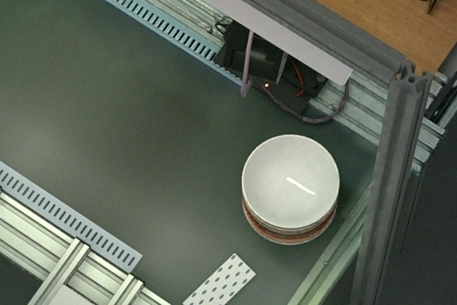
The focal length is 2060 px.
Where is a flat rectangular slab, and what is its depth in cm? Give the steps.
Location: (225, 281)
Edges: (208, 277), (229, 299)
Span in pixels = √((229 - 208)² + (299 - 277)²) = 30 px
True span ≈ 5.2 cm
Distance from the camera = focal length · true span / span in pixels = 2060 · 5.2 / 30 = 357.1 cm
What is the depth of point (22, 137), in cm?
359.8
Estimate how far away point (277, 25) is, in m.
2.66
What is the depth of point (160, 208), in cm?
354.6
